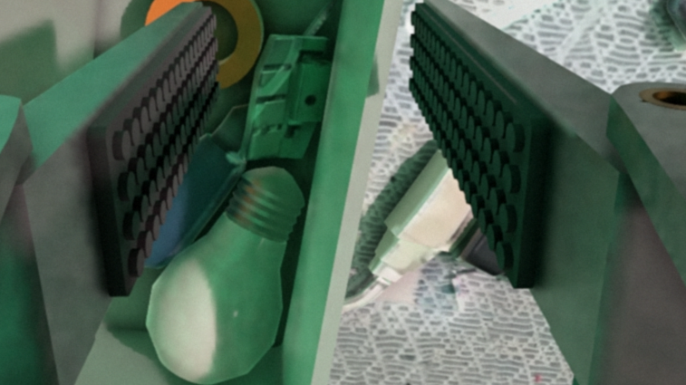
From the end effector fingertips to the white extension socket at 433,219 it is 120 mm.
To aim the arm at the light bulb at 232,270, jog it 27 mm left and 90 mm down.
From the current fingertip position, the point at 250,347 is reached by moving 21 mm left, 113 mm down and 43 mm forward.
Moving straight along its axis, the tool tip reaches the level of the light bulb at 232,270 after 53 mm.
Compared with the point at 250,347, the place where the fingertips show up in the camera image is higher.
